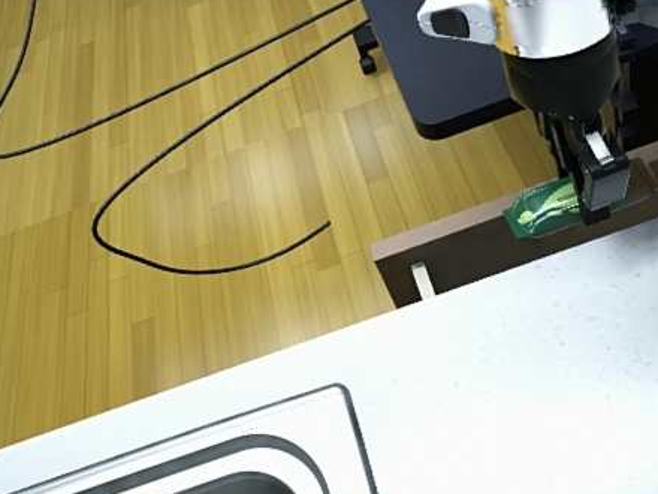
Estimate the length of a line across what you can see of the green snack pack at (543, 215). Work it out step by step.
True span ≈ 4.0 cm
Opposite edges: (534, 188), (550, 233)
Apparent span = sqrt((550 - 534)^2 + (233 - 188)^2) = 48 px
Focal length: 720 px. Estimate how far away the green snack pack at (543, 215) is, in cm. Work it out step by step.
Depth = focal length * true span / apparent span = 720 * 4.0 / 48 = 60.0 cm
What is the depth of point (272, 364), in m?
0.568
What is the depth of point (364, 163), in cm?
182.5
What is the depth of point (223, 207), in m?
1.858
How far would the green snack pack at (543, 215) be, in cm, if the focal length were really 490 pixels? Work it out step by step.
Depth = focal length * true span / apparent span = 490 * 4.0 / 48 = 40.8 cm
